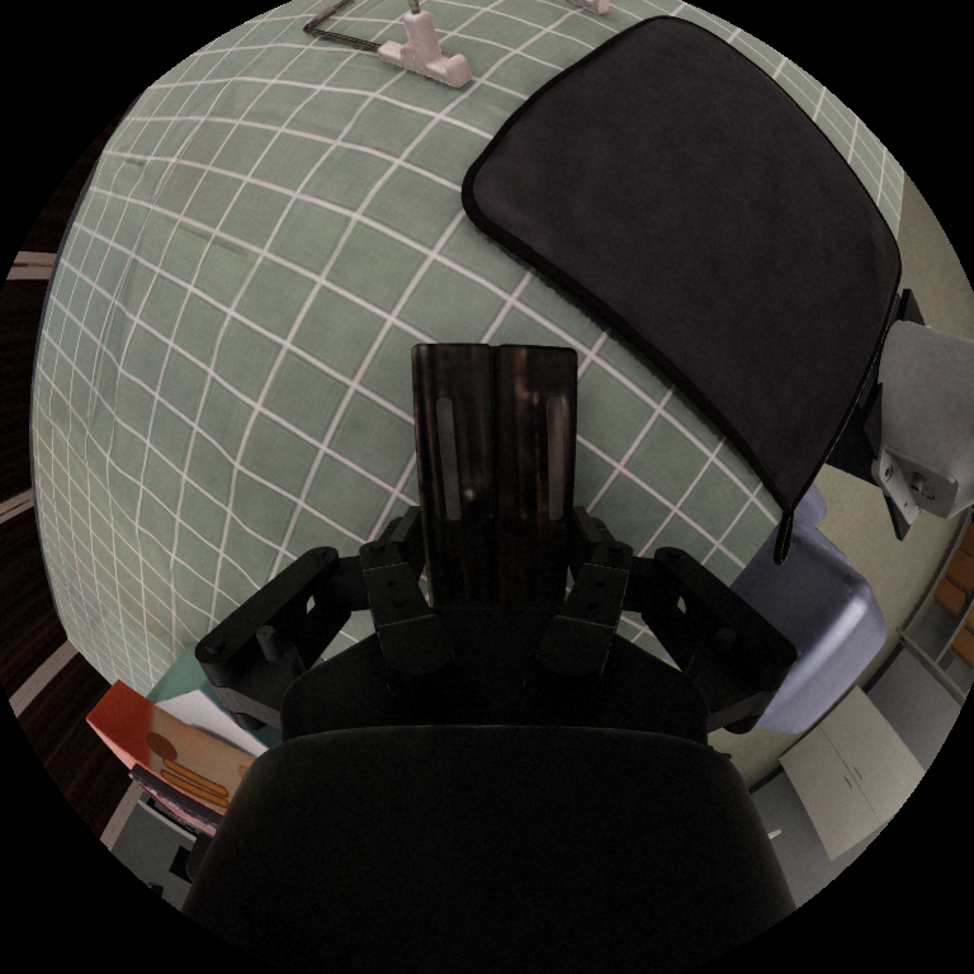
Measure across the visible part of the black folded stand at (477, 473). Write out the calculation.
True size ≈ 5.8 cm
Endpoints: (417, 473), (574, 475)
Size in pixels = sqrt((574 - 417)^2 + (475 - 473)^2) = 157 px
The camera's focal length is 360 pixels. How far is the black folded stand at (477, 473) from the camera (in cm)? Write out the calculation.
Distance from the camera = focal length * true size / size in pixels = 360 * 5.8 / 157 = 13.3 cm
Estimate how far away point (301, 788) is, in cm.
2.0
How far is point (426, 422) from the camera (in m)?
0.126
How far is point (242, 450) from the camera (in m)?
0.178
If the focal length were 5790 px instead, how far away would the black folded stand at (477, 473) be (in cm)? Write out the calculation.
Distance from the camera = focal length * true size / size in pixels = 5790 * 5.8 / 157 = 213.9 cm
